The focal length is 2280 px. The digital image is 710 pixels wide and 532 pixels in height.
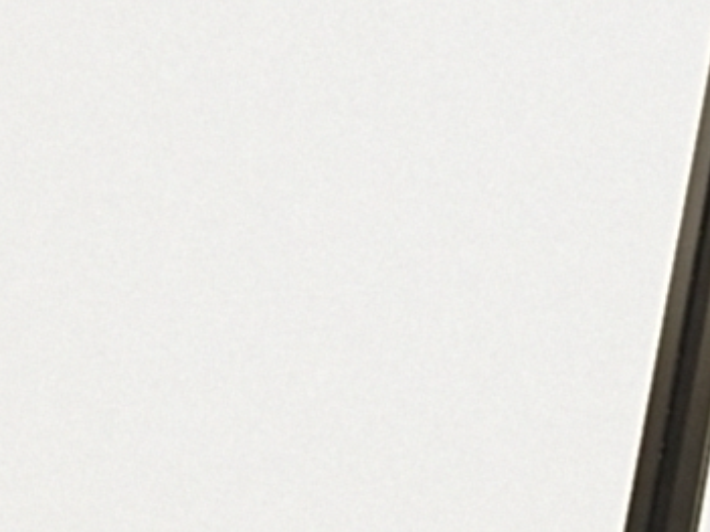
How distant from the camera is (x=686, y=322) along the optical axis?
0.687 metres

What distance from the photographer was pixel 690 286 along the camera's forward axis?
0.686 metres

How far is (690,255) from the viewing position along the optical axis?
0.689 m

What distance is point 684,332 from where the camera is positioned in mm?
686
